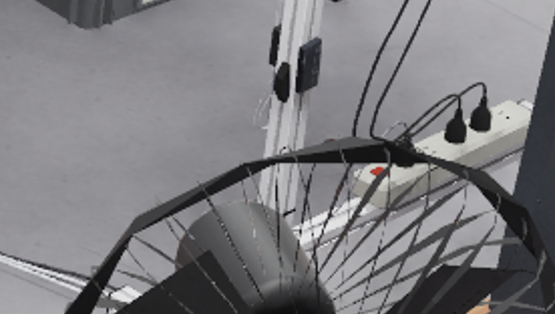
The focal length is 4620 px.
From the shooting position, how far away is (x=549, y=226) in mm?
4349

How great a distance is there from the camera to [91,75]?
5.812m

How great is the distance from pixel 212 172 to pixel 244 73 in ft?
0.846

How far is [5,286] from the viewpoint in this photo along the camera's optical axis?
5.357 metres

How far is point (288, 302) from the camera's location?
343.7 centimetres

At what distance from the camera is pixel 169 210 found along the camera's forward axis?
3.293m

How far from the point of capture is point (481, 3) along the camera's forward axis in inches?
240.32

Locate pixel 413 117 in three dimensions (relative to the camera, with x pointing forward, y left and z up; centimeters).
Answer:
(581.7, -17.1, 4.9)

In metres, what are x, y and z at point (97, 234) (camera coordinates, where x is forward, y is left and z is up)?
(5.483, 0.214, -0.092)

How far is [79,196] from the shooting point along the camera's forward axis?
5554 mm

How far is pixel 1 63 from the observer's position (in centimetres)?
581.1

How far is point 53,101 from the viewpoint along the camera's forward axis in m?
5.743

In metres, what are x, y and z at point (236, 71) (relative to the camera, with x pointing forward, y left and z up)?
(5.865, 0.052, 0.109)
